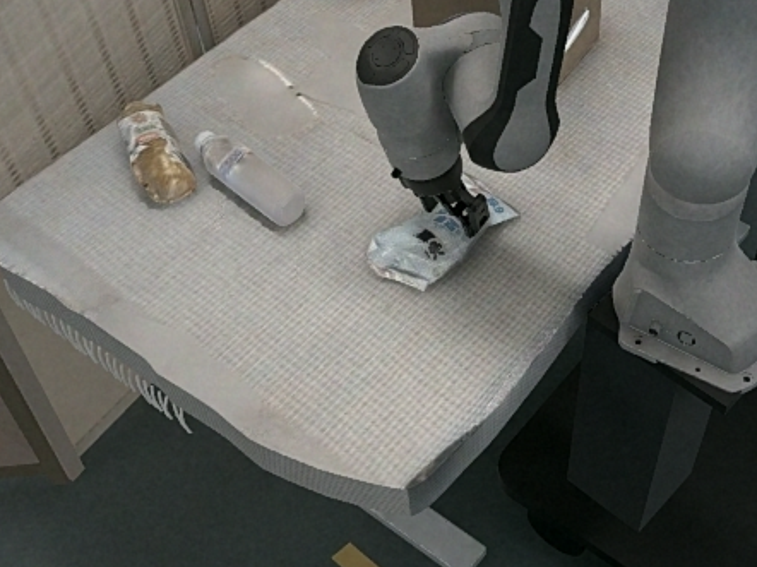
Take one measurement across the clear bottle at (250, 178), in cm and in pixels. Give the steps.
True size ≈ 5.7 cm
Edge pixels: (238, 195), (264, 161)
Size in the image = √((264 - 238)² + (195 - 161)²) = 43 px
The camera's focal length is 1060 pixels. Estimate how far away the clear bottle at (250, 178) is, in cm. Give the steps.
Distance from the camera = focal length × true size / size in the image = 1060 × 5.7 / 43 = 140.5 cm
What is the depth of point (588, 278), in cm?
134.9
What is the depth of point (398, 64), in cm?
106.4
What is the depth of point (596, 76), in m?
1.572
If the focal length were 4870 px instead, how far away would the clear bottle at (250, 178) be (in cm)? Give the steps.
Distance from the camera = focal length × true size / size in the image = 4870 × 5.7 / 43 = 645.6 cm
